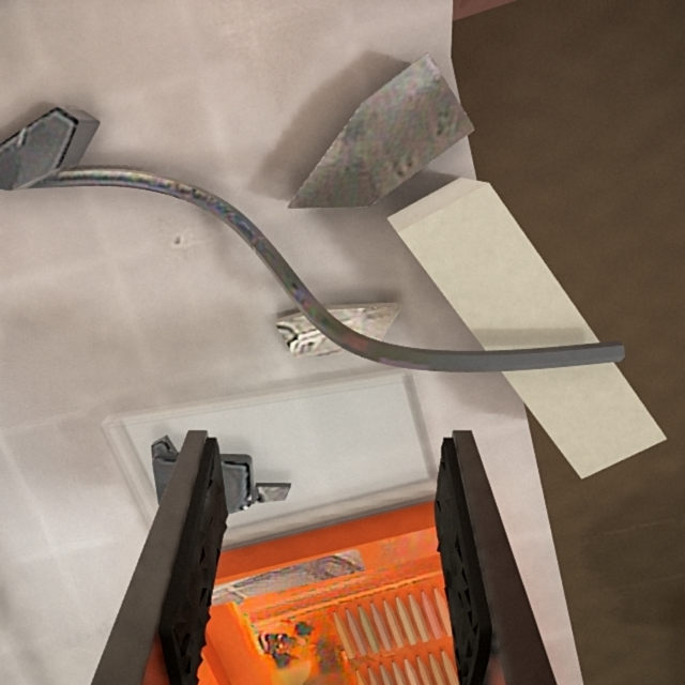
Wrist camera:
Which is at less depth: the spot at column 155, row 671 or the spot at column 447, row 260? the spot at column 155, row 671
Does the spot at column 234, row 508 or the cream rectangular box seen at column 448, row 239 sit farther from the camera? the spot at column 234, row 508
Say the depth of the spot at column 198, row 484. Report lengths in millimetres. 123 millimetres
